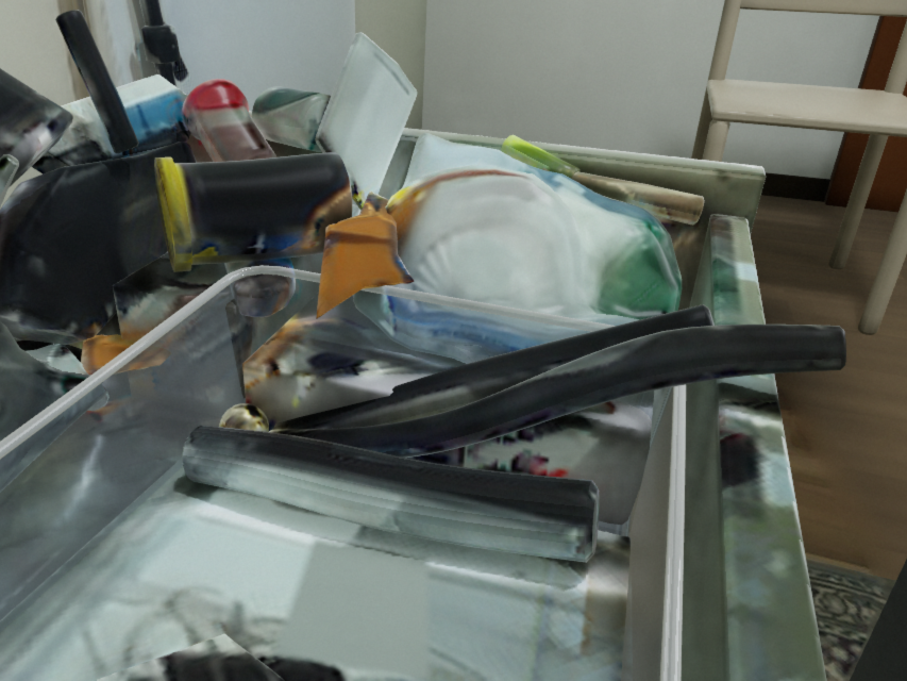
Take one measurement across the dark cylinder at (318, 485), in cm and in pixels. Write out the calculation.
True span ≈ 2.1 cm
Opposite edges: (314, 511), (327, 441)
Span in the image = √((327 - 314)² + (511 - 441)²) = 71 px
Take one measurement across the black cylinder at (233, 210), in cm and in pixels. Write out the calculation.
True span ≈ 7.0 cm
Opposite edges: (160, 215), (351, 203)
Span in the image = √((351 - 160)² + (215 - 203)²) = 191 px
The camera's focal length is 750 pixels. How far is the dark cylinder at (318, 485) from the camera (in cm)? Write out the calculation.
Depth = focal length × true span / span in the image = 750 × 2.1 / 71 = 22.2 cm
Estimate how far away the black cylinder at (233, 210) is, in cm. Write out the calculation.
Depth = focal length × true span / span in the image = 750 × 7.0 / 191 = 27.5 cm
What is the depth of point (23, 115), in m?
0.253
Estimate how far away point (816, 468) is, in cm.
123.4
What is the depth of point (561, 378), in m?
0.207
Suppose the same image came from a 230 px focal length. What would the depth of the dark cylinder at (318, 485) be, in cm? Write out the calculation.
Depth = focal length × true span / span in the image = 230 × 2.1 / 71 = 6.8 cm
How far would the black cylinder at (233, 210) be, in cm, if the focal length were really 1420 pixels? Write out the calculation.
Depth = focal length × true span / span in the image = 1420 × 7.0 / 191 = 52.0 cm
